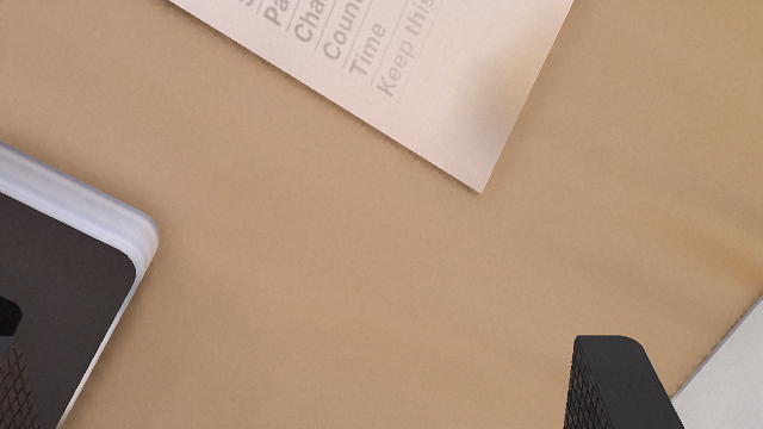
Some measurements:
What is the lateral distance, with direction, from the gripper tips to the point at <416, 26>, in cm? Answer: right: 1.8 cm
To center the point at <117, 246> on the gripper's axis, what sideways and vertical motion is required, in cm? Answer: left: 4.4 cm, down: 1.1 cm
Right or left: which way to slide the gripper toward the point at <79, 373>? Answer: left
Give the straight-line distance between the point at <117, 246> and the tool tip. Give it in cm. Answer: 7.8 cm
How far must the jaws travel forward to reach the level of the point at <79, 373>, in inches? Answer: 2.5 in
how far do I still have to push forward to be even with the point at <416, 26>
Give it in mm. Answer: 80 mm
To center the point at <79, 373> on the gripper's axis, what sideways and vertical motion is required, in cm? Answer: left: 5.7 cm, down: 4.3 cm
